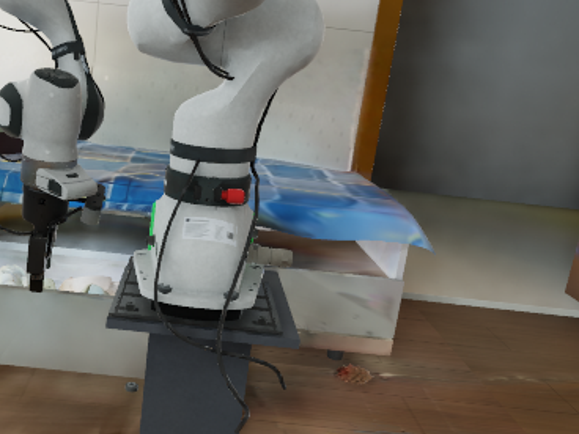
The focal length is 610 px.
Operator: Say the depth of pixel <167, 340>. I need it in feet.
Robot: 2.5 feet
Operator: Compute the depth of the blue patterned cloth cover @ <321, 216> in camera coordinates. I need it in feet.
Robot: 4.2 feet
Operator: How far away does pixel <74, 319> sit from the point where this was shot in feet?
Robot: 3.4 feet
Operator: Work out how far pixel <266, 27> is from the camera's viewpoint. I need it in feet.
Robot: 2.4 feet
Operator: Report the depth value at pixel <431, 426>. I need it in feet.
Robot: 4.3 feet
Operator: What distance is pixel <351, 321> from the camera at in feet?
Robot: 4.6 feet
Operator: For this image, determine the depth of pixel <482, 349>. I need it in feet.
Robot: 5.8 feet
